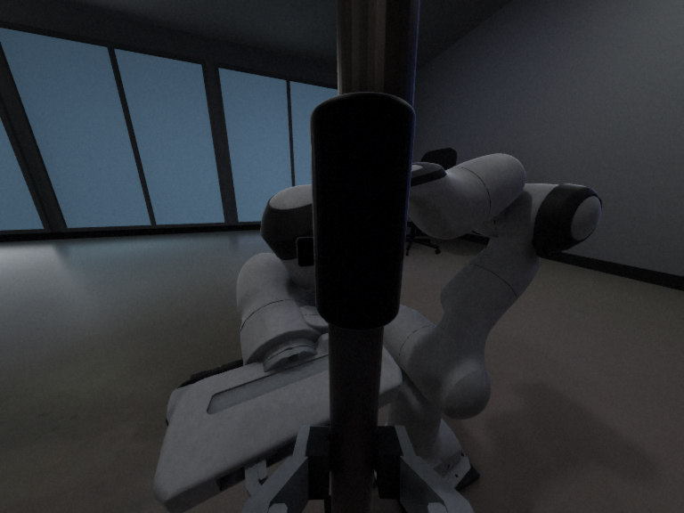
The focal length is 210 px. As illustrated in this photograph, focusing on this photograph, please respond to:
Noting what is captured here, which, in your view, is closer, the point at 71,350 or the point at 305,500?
the point at 305,500

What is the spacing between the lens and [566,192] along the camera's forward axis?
0.323m

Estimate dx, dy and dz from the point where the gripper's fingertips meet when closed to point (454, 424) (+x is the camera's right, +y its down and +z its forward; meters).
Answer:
(0.326, 0.405, 0.524)

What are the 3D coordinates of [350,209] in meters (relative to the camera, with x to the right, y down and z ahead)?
(0.002, -0.012, 0.053)

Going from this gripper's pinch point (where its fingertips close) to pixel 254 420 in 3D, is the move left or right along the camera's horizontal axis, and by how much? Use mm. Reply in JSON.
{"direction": "left", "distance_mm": 73}

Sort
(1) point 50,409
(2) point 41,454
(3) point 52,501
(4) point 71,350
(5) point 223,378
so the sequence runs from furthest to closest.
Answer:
(4) point 71,350 → (1) point 50,409 → (2) point 41,454 → (3) point 52,501 → (5) point 223,378

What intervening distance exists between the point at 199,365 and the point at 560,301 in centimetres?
201.0

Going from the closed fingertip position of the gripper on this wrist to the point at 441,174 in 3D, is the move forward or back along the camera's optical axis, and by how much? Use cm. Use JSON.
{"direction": "forward", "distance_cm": 17.9}

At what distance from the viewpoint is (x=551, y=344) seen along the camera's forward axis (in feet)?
3.172

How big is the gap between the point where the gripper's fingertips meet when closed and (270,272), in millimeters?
221

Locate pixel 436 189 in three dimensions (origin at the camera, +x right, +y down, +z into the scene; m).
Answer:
(0.125, -0.089, 0.283)

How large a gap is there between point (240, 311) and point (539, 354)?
1.205m

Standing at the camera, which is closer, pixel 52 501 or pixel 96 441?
pixel 52 501

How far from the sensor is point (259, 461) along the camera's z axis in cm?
15.2

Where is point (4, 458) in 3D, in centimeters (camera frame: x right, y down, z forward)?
(-84.8, 50.8, 53.9)

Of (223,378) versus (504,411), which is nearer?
(223,378)

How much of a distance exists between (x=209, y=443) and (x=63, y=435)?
34.72 inches

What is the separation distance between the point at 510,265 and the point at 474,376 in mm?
213

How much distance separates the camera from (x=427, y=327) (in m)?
0.417

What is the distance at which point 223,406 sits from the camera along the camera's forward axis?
17.4 centimetres

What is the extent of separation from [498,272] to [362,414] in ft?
1.407

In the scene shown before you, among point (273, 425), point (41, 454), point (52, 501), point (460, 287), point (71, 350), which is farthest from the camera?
point (71, 350)

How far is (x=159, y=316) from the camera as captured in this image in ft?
3.771

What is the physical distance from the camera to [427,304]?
130.5 centimetres

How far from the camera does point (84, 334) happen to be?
1002 mm

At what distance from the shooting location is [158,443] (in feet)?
1.877

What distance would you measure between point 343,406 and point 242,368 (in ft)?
0.531
